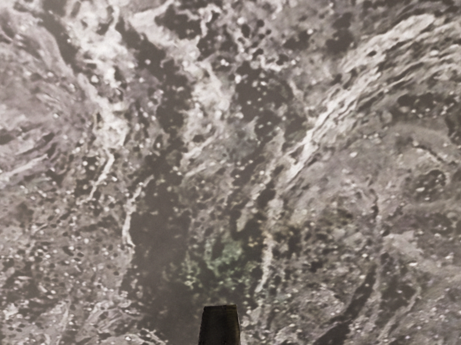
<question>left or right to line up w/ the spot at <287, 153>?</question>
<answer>Going by the photo, left.</answer>
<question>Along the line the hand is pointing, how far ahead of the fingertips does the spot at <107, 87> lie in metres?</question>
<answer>Roughly 0.095 m ahead of the tips.</answer>
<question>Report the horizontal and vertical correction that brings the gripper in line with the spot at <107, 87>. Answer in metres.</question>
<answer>Translate 0.079 m to the left and 0.045 m up.</answer>
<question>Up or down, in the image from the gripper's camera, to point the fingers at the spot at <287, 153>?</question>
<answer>The answer is up.</answer>
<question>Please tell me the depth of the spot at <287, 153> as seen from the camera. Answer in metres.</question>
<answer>Estimated at 0.261 m.</answer>
